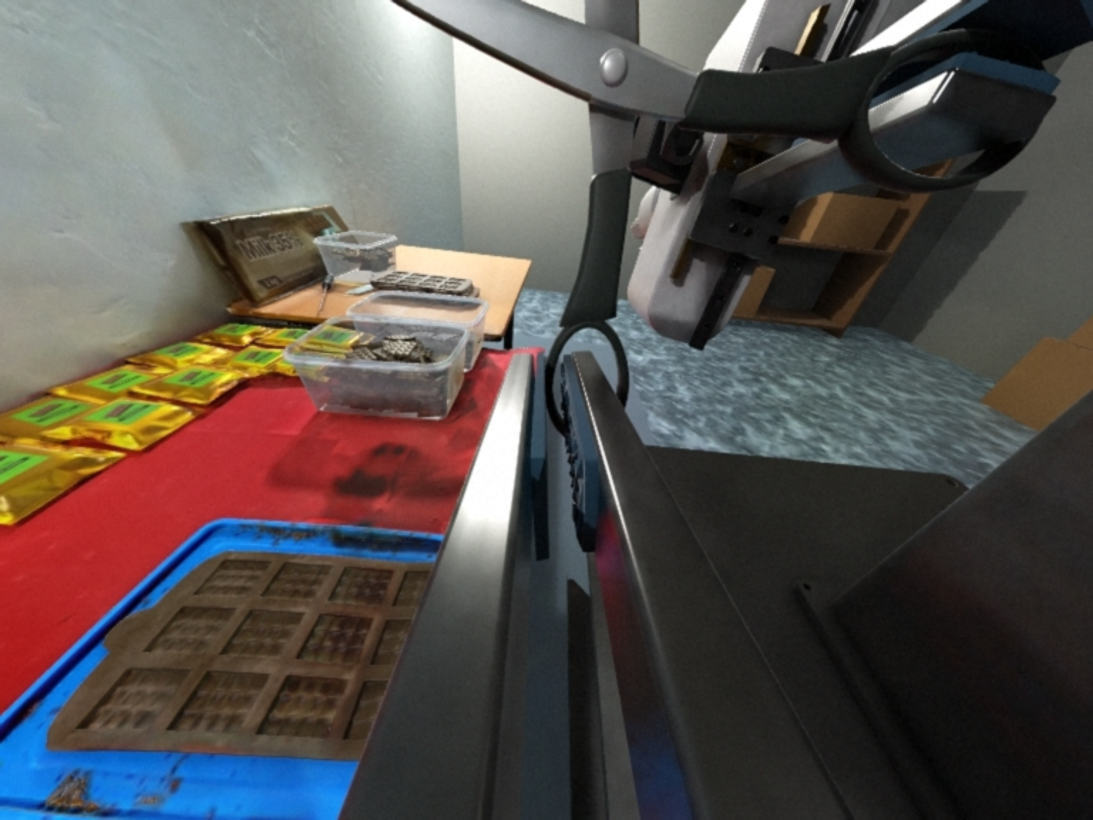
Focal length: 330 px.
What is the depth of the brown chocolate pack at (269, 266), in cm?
64.5
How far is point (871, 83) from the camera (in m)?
0.06
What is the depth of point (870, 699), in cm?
24.0
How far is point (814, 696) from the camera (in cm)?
24.8
